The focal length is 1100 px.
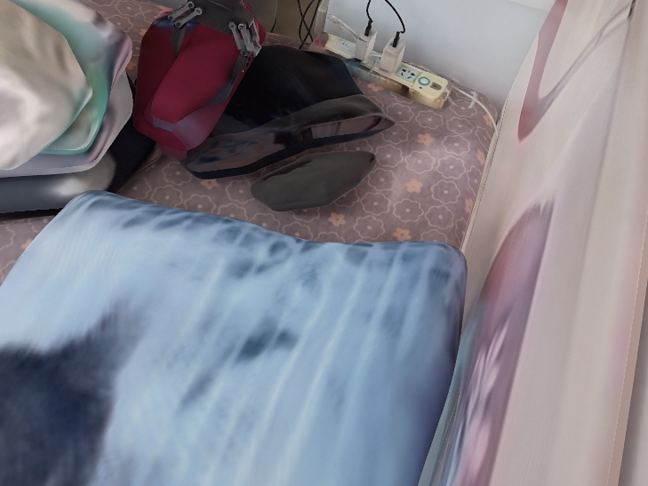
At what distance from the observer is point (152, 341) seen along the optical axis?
1.22 meters

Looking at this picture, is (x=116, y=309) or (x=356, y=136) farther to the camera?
(x=356, y=136)

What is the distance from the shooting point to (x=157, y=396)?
1.17 meters

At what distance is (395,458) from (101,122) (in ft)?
2.09

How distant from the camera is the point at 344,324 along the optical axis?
1.19m

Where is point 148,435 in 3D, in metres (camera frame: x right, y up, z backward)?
(-0.183, -0.201, -1.140)

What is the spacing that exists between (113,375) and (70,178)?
1.287 feet

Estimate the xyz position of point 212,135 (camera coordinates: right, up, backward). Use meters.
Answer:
(-0.167, 0.160, -1.627)

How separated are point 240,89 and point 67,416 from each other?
0.70m

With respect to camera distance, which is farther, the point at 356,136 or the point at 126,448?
the point at 356,136

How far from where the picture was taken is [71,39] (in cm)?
147.8

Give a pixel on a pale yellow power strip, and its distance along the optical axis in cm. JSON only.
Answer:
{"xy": [425, 84], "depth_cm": 178.1}

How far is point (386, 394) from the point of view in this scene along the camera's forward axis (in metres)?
1.12

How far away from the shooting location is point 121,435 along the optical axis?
114.6cm

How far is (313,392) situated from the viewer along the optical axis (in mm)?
1127

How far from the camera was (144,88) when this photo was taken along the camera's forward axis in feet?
5.26

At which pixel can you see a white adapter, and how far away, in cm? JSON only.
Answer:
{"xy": [392, 60], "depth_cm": 177.0}

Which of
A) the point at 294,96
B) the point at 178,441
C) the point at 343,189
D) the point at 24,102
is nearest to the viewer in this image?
the point at 178,441

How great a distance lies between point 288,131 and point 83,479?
26.60 inches
